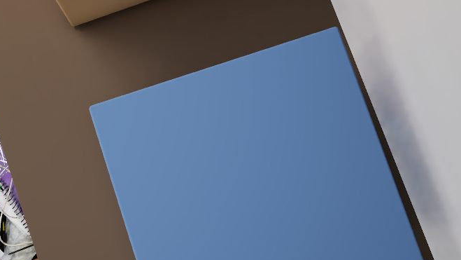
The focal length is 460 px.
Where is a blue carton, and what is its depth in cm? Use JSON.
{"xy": [207, 192], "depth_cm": 30.3}
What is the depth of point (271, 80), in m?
0.31
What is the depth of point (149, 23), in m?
0.40
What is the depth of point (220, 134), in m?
0.31
